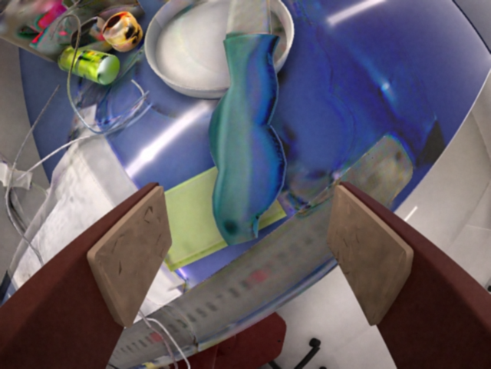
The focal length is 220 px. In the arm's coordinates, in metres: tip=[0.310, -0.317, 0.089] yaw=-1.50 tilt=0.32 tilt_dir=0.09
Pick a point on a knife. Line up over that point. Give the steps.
Knife: at (251, 142)
Going straight down, the gripper lands at: (249, 206)
Gap right in the image ≈ 0.001 m
Gap up in the image ≈ 0.030 m
Image right, in the arm's axes = (cos(yaw), sin(yaw)) = (cos(-1.50), sin(-1.50)) = (0.071, -0.997)
Image up, in the arm's axes = (-sin(yaw), cos(yaw)) = (0.997, 0.071)
Move = gap right · image right + gap up · image up = 0.001 · (0.071, -0.997) + 0.030 · (0.997, 0.071) = (0.030, 0.001) m
Goal = tip + move = (0.310, -0.317) + (0.030, 0.001) = (0.340, -0.316) m
Length of the move = √(0.030² + 0.001²) = 0.030 m
Lined up to begin with (within 0.02 m)? 0.030 ≥ 0.02, so no
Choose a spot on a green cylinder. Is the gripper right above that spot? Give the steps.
Green cylinder: at (90, 70)
Going straight down, the gripper lands at: (249, 206)
Gap right in the image ≈ -0.113 m
Gap up in the image ≈ 0.093 m
Image right, in the arm's axes = (cos(yaw), sin(yaw)) = (cos(-1.50), sin(-1.50)) = (0.071, -0.997)
Image up, in the arm's axes = (-sin(yaw), cos(yaw)) = (0.997, 0.071)
Move = gap right · image right + gap up · image up = -0.113 · (0.071, -0.997) + 0.093 · (0.997, 0.071) = (0.085, 0.119) m
Goal = tip + move = (0.310, -0.317) + (0.085, 0.119) = (0.395, -0.198) m
Length of the move = √(0.085² + 0.119²) = 0.146 m
Lined up (within 0.02 m)? 0.146 ≥ 0.02, so no
